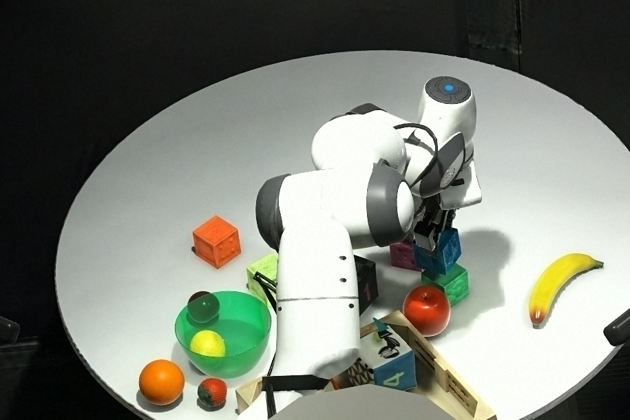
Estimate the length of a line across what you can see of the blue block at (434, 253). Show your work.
True size ≈ 7.6 cm
Edges: (414, 257), (460, 249)
Size in pixels = √((460 − 414)² + (257 − 249)²) = 47 px
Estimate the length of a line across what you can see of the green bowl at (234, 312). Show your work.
True size ≈ 15.2 cm
Edges: (193, 363), (258, 298)
Size in pixels = √((258 − 193)² + (363 − 298)²) = 92 px
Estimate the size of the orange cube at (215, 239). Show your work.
True size ≈ 7.4 cm
Edges: (204, 223), (230, 260)
Size in pixels = √((230 − 204)² + (260 − 223)²) = 45 px
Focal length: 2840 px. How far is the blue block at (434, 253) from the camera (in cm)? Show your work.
Distance from the camera = focal length × true size ÷ size in pixels = 2840 × 7.6 ÷ 47 = 459.2 cm
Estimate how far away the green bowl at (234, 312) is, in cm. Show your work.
Distance from the camera = focal length × true size ÷ size in pixels = 2840 × 15.2 ÷ 92 = 469.2 cm
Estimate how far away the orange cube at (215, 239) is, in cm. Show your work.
Distance from the camera = focal length × true size ÷ size in pixels = 2840 × 7.4 ÷ 45 = 467.0 cm
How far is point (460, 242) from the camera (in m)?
4.684
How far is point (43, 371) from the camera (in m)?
5.574
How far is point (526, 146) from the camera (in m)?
4.851
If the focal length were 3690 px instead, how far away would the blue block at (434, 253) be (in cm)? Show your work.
Distance from the camera = focal length × true size ÷ size in pixels = 3690 × 7.6 ÷ 47 = 596.7 cm
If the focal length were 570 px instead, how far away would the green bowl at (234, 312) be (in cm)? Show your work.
Distance from the camera = focal length × true size ÷ size in pixels = 570 × 15.2 ÷ 92 = 94.2 cm
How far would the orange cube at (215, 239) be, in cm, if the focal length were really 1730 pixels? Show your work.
Distance from the camera = focal length × true size ÷ size in pixels = 1730 × 7.4 ÷ 45 = 284.5 cm
